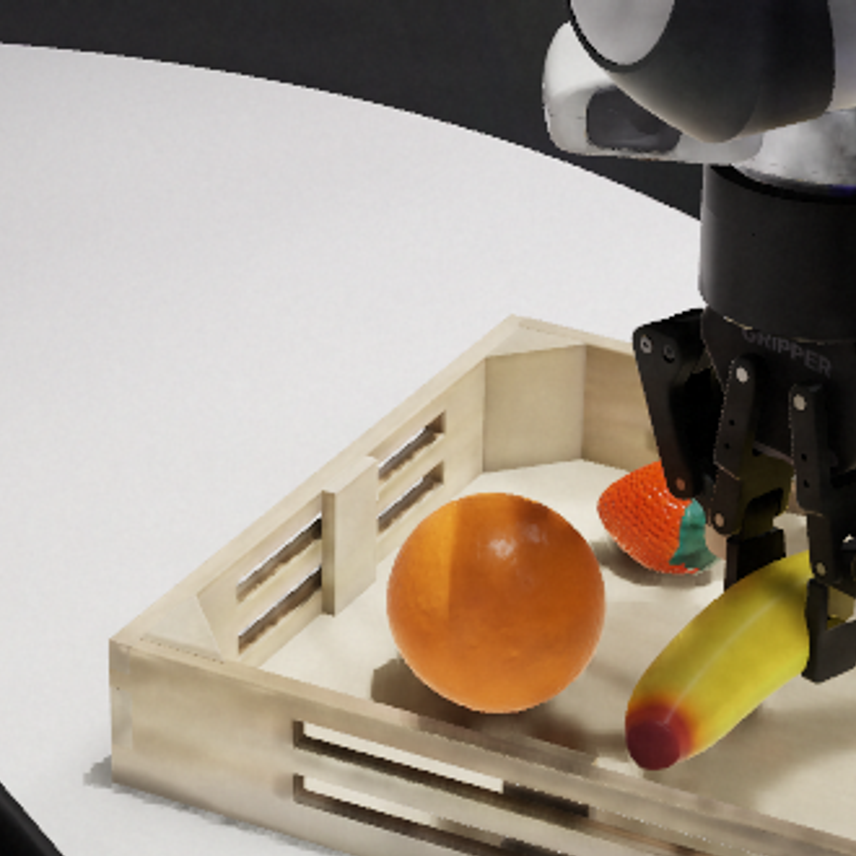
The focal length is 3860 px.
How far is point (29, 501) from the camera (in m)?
1.412
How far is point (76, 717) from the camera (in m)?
1.283
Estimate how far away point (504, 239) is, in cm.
163.3
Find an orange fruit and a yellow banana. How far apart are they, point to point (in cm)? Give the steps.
Orange fruit: pixel (504, 616), depth ≈ 124.4 cm
Yellow banana: pixel (769, 644), depth ≈ 122.8 cm
Difference in the image plane ≈ 8.5 cm
Depth difference = 124.4 - 122.8 = 1.6 cm
Distance = √(difference in the image plane² + depth difference²) = √(8.5² + 1.6²) = 8.6 cm
